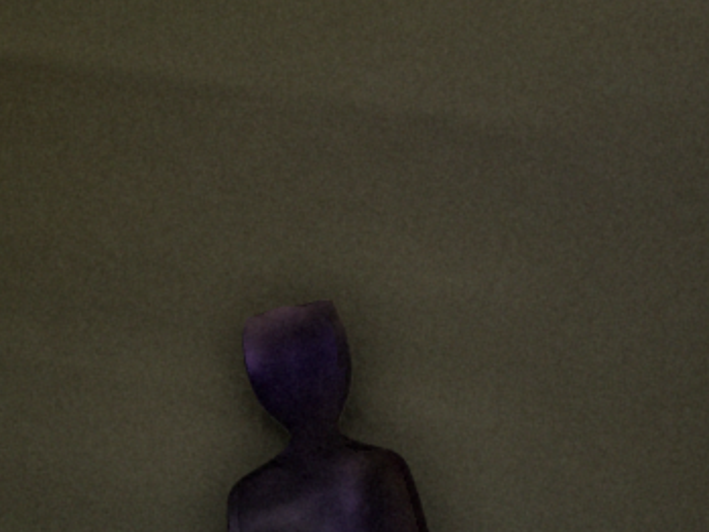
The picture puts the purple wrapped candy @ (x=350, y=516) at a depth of 12.4 cm.
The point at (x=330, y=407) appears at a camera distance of 13.3 cm.
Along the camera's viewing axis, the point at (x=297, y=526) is 12.4 cm out.
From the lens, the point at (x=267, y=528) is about 12.4 cm away.
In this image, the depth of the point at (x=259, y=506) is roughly 12.6 cm.
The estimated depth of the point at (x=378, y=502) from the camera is 12.5 cm.
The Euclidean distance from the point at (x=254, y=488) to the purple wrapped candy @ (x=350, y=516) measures 1.1 cm.
